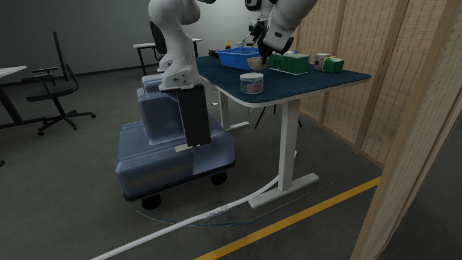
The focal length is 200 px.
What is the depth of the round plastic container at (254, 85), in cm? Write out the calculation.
Physical size ≈ 9.7 cm
Opposite edges: (240, 86), (263, 86)
Apparent size = 263 - 240 = 23 px
Depth = focal length × physical size / apparent size = 200 × 9.7 / 23 = 84.3 cm
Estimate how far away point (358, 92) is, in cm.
160.2
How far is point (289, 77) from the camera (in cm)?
106.1
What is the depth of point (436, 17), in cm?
104.5
